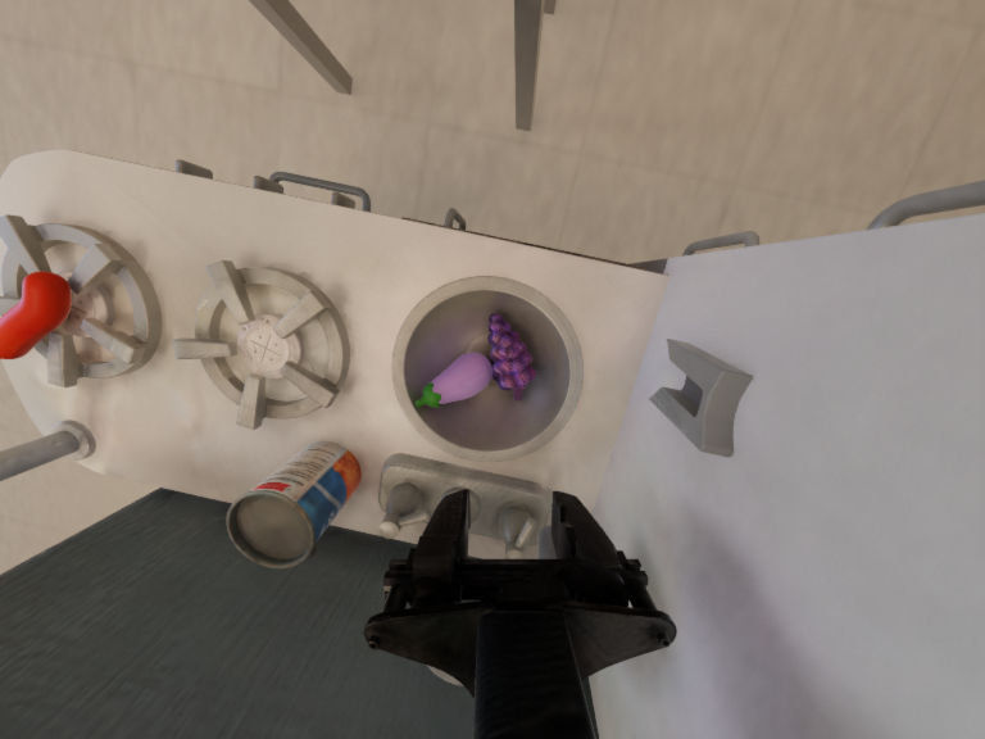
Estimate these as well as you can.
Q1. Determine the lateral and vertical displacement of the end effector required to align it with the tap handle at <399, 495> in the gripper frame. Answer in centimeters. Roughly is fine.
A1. 9 centimeters to the left, 6 centimeters down.

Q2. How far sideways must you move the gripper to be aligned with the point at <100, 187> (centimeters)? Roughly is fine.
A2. 32 centimeters to the left.

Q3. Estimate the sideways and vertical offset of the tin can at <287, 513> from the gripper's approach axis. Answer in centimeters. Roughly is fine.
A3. 16 centimeters to the left, 5 centimeters down.

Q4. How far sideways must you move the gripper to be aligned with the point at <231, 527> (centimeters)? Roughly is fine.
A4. 20 centimeters to the left.

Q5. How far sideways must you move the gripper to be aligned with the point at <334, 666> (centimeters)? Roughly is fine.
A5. 14 centimeters to the left.

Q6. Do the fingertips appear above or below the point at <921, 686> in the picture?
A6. Above.

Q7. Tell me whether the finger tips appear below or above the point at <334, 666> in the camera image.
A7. Above.

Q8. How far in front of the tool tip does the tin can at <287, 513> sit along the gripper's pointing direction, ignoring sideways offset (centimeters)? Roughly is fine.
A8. 7 centimeters.

